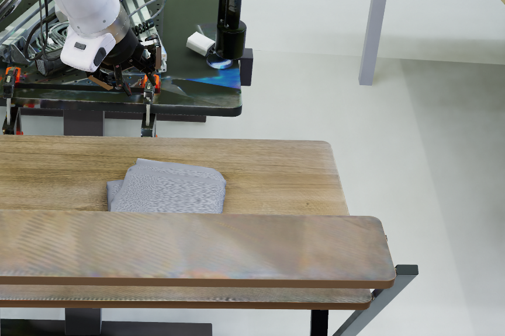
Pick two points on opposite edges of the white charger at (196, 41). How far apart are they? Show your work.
Actual span ≈ 5.7 cm
Edges: (188, 37), (212, 50)
Span in the image = √((212 - 188)² + (50 - 37)²) = 27 px
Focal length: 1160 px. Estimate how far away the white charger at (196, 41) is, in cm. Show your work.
Distance from the camera = focal length · actual span / span in the image = 1160 · 5.7 / 27 = 244.9 cm
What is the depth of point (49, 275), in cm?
159.4
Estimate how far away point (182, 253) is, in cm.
165.0
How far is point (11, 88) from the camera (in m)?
2.152
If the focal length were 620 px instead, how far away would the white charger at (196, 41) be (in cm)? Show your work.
Distance from the camera = focal length · actual span / span in the image = 620 · 5.7 / 27 = 130.9 cm
